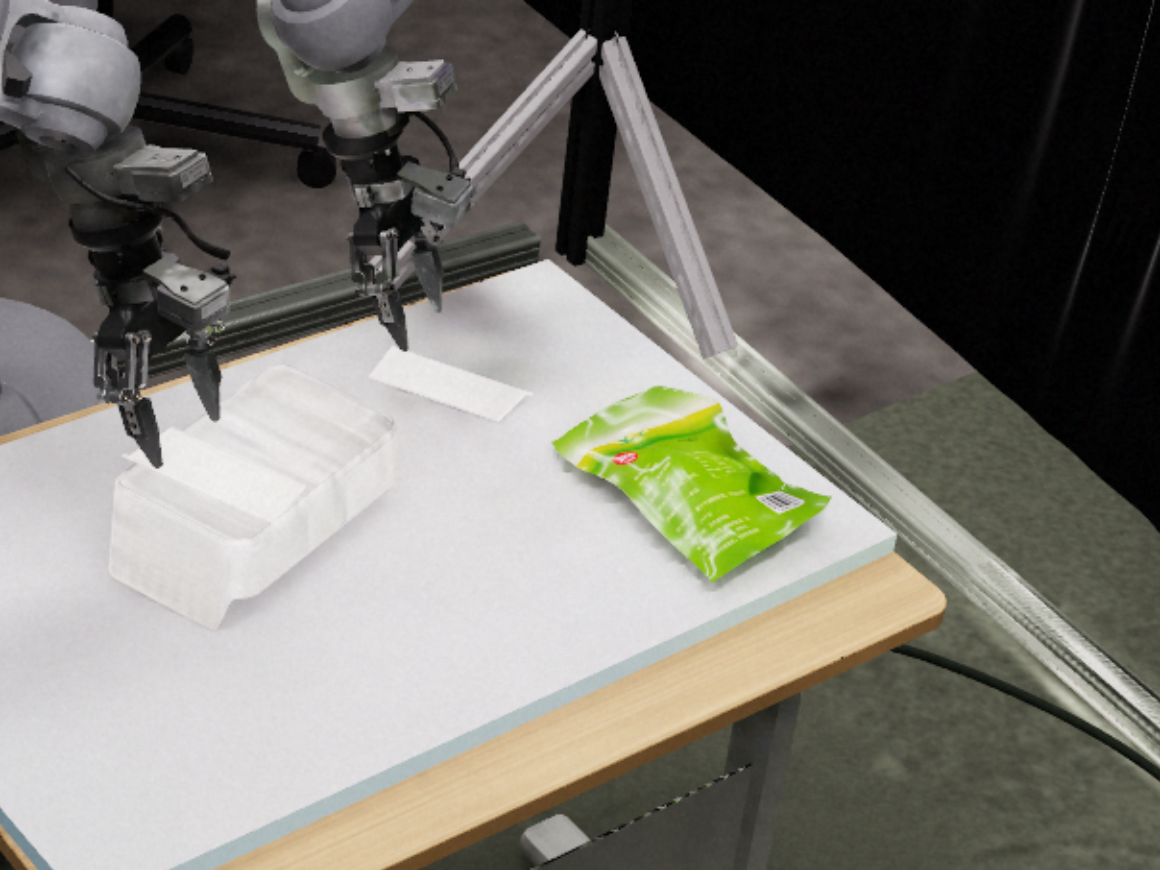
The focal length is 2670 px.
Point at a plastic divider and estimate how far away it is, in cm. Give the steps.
Pixel: (415, 373)
Edge pixels: (380, 361), (514, 407)
Apparent span = sqrt((514 - 380)^2 + (407 - 361)^2) = 142 px
Actual span ≈ 13.1 cm
Distance from the camera = focal length * actual span / apparent span = 2670 * 13.1 / 142 = 246.3 cm
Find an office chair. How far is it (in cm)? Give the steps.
Pixel: (319, 175)
Edge pixels: (153, 94), (335, 164)
Apparent span = sqrt((335 - 153)^2 + (164 - 94)^2) = 195 px
Actual span ≈ 27.0 cm
Distance from the camera = focal length * actual span / apparent span = 2670 * 27.0 / 195 = 369.7 cm
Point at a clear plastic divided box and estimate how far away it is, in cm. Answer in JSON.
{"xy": [156, 542], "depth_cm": 207.9}
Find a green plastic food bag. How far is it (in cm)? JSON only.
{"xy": [700, 458], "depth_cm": 228.9}
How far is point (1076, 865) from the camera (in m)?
2.943
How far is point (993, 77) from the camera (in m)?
3.526
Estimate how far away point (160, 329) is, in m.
2.037
